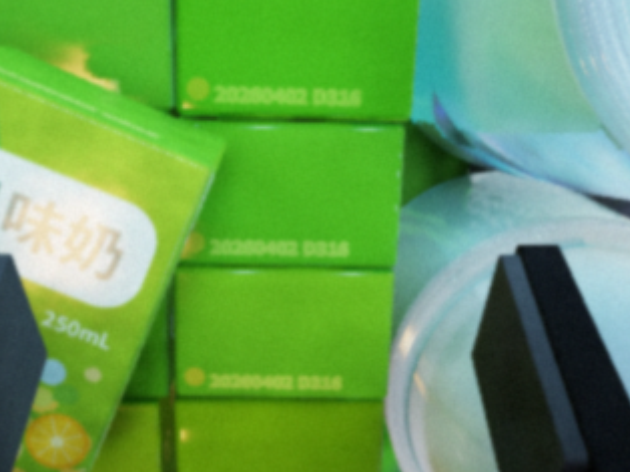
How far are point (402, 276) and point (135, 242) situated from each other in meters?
0.118

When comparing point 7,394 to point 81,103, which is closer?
point 7,394

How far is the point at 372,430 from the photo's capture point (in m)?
0.221

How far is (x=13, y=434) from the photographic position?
0.113m

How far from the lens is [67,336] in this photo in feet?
0.540

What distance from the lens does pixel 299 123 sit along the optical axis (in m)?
0.196

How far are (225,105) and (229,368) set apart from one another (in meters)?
0.078

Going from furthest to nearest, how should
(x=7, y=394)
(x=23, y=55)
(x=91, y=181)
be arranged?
(x=23, y=55) → (x=91, y=181) → (x=7, y=394)

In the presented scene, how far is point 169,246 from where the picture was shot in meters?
0.160

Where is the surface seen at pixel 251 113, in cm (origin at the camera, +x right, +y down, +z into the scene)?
(-1.8, -3.4, 19.4)

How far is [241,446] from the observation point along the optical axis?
22.1 cm

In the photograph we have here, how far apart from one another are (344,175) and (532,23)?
2.53 inches

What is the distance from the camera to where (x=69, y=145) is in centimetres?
15.2

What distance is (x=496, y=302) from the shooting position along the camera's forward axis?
0.381ft

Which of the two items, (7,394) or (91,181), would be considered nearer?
(7,394)

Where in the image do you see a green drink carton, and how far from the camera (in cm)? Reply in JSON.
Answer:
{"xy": [318, 49], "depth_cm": 18.9}

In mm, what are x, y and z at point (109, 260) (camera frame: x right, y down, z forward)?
(-47, 5, 160)

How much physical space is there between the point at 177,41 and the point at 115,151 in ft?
0.160
